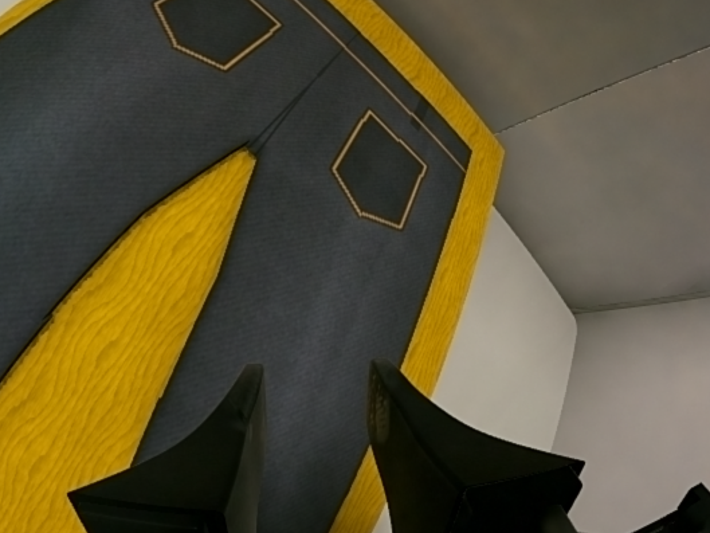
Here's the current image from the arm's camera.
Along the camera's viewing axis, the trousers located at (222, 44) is 8.2 inches out.
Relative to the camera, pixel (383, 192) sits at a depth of 10.5 inches.
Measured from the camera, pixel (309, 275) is 8.8 inches away.
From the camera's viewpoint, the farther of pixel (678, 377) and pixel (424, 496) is pixel (678, 377).
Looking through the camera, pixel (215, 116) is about 7.9 inches away.
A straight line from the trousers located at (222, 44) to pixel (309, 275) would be 5.7 inches long.
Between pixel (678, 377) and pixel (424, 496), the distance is 26.7 inches.
